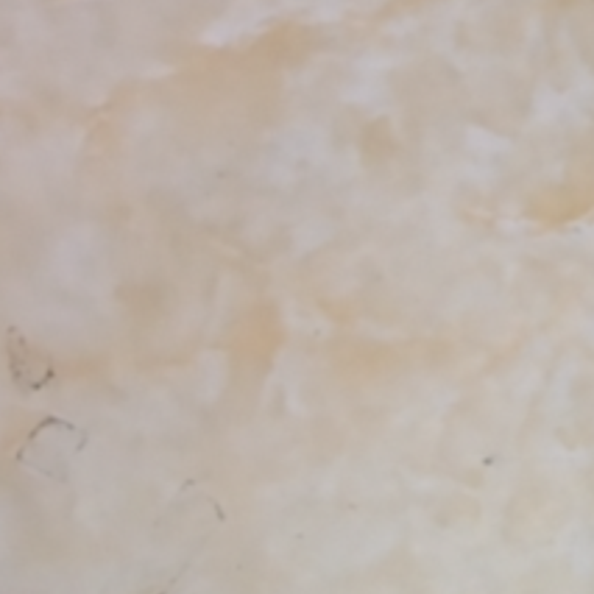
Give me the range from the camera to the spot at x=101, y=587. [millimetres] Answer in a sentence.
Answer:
The z-distance from the camera to the spot at x=101, y=587 is 318 millimetres.
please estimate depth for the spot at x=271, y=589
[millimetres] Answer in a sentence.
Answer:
From where the picture was taken, the spot at x=271, y=589 is about 326 millimetres away.
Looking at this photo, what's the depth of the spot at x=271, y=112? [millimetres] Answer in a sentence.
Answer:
The distance between the camera and the spot at x=271, y=112 comes out to 313 millimetres.
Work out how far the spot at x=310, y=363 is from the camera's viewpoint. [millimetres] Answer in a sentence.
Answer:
From the lens, the spot at x=310, y=363 is about 321 millimetres away.
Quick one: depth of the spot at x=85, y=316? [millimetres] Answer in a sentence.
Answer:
Looking through the camera, the spot at x=85, y=316 is about 310 millimetres away.
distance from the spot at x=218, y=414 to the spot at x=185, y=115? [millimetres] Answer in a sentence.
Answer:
The Euclidean distance from the spot at x=218, y=414 to the spot at x=185, y=115 measures 66 millimetres.
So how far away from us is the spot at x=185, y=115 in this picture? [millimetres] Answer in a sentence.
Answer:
The photo places the spot at x=185, y=115 at a depth of 309 millimetres.
